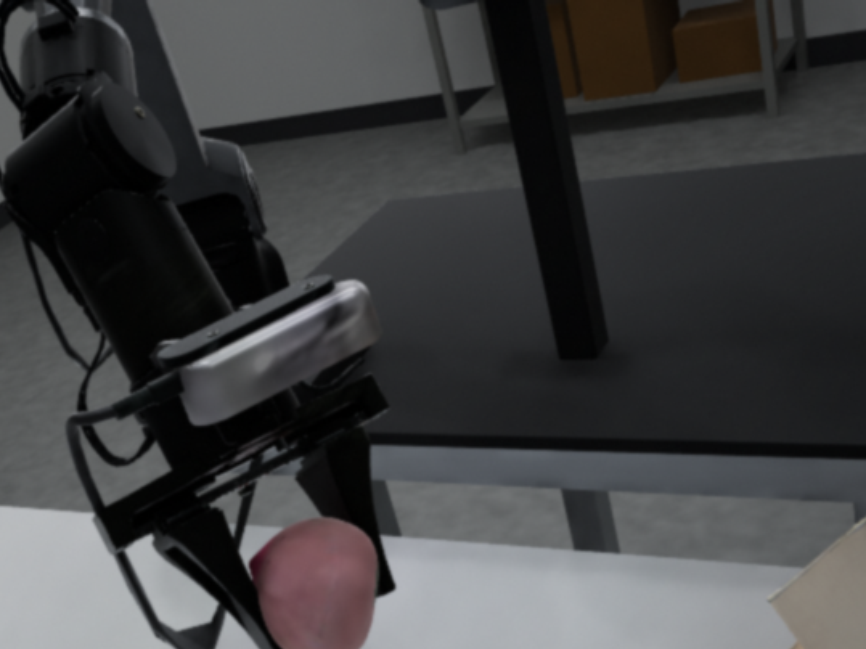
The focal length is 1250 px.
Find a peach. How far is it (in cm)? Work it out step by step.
Location: (306, 575)
Edge pixels: (260, 609), (379, 575)
Apparent size = √((379 − 260)² + (609 − 575)²) = 124 px
Actual size ≈ 5.3 cm
Distance = focal length × actual size / apparent size = 1250 × 5.3 / 124 = 53.4 cm
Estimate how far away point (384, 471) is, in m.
0.960
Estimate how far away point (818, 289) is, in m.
0.915
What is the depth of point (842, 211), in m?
1.016
